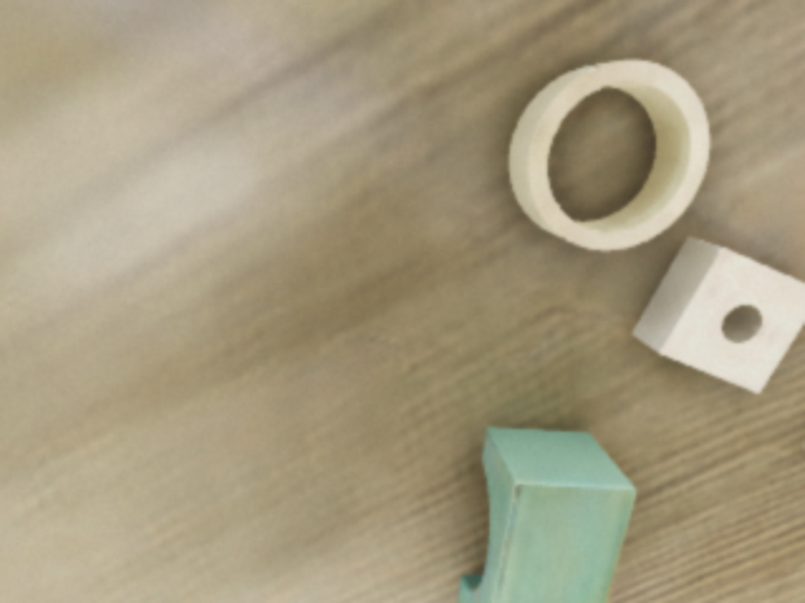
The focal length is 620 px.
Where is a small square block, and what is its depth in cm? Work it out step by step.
Position in the image: (687, 314)
Edge pixels: (702, 370), (751, 260)
Apparent size = sqrt((751 - 702)^2 + (370 - 260)^2) = 120 px
Real size ≈ 2.9 cm
Distance from the camera = focal length * real size / apparent size = 620 * 2.9 / 120 = 15.0 cm
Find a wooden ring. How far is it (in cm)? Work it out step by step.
Position in the image: (528, 175)
Edge pixels: (510, 155), (708, 155)
Apparent size = 708 - 510 = 198 px
Real size ≈ 4.2 cm
Distance from the camera = focal length * real size / apparent size = 620 * 4.2 / 198 = 13.2 cm
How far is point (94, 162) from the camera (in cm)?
14.6
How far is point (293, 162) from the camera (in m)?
0.147
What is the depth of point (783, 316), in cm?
14.9
